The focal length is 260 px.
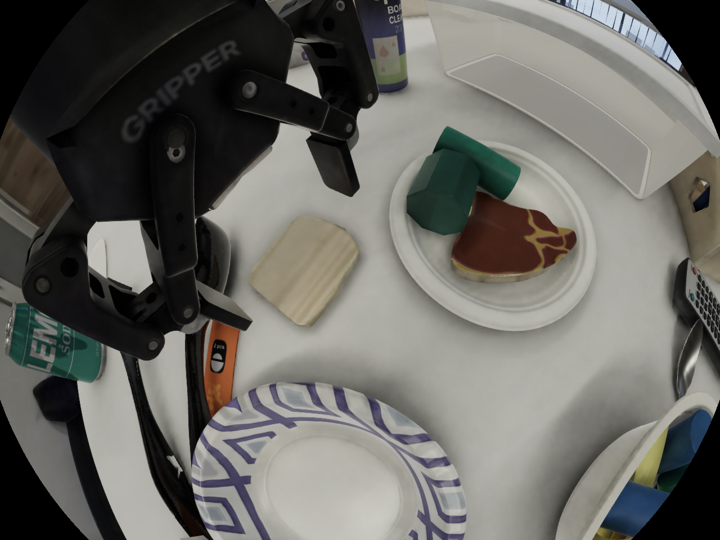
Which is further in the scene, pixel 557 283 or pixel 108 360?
pixel 108 360

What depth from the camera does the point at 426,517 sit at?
0.296ft

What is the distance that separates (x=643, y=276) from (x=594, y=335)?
86mm

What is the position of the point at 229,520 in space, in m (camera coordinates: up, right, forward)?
(-0.149, -0.078, 0.092)

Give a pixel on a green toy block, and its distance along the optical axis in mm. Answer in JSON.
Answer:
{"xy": [437, 206], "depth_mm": 144}

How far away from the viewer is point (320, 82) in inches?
4.07

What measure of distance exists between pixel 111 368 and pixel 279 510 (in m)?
0.230

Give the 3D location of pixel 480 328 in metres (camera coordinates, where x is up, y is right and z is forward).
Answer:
(-0.035, 0.072, 0.145)

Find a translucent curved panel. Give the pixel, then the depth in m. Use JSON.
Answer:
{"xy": [496, 7], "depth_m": 0.122}

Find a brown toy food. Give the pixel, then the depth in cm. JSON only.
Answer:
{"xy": [523, 233], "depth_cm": 14.5}

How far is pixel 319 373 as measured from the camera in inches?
5.93

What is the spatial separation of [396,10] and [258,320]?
0.302m

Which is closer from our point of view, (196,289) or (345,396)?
(196,289)

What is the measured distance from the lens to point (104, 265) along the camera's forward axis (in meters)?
0.239

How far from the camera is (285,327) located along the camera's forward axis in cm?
16.6

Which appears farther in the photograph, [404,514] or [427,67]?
[427,67]

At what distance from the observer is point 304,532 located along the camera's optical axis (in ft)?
0.341

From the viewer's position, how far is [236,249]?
0.200 m

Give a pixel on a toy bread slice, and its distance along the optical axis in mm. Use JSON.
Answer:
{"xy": [312, 246], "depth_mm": 178}

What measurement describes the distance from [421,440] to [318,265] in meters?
0.121

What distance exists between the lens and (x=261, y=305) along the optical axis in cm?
17.6
